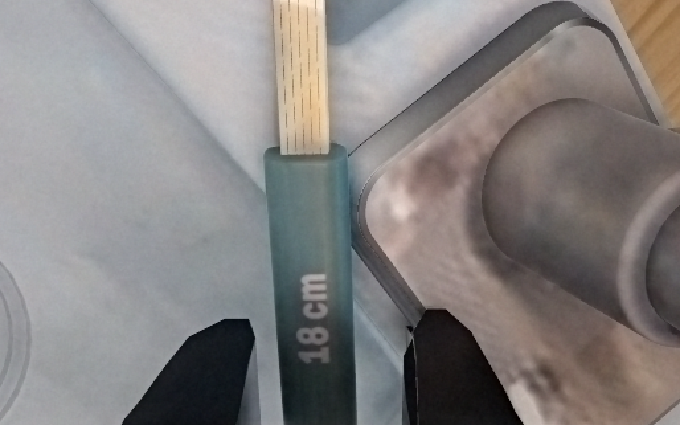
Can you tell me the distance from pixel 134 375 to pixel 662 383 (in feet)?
0.40

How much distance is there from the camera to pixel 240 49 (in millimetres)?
147

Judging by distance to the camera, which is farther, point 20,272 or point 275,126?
point 20,272

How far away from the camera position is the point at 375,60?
15.5cm

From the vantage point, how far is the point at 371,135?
6.25 inches

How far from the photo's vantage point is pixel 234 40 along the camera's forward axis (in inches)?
5.78

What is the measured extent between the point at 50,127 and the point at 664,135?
0.417ft

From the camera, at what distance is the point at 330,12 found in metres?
0.17

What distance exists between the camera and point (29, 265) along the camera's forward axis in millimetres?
209

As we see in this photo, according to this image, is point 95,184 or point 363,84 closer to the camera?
point 363,84

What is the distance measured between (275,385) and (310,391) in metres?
0.08

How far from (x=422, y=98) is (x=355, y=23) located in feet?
0.06

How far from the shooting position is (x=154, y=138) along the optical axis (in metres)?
0.21

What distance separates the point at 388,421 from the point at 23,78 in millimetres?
124

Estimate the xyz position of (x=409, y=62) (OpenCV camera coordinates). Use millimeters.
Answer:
(12, -25, 157)

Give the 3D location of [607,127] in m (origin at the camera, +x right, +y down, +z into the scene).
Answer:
(0.040, -0.013, 0.142)

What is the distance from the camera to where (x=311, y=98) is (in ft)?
0.49

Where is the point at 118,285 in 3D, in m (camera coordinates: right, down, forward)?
(-0.051, 0.017, 0.217)

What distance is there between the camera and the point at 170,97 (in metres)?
0.21
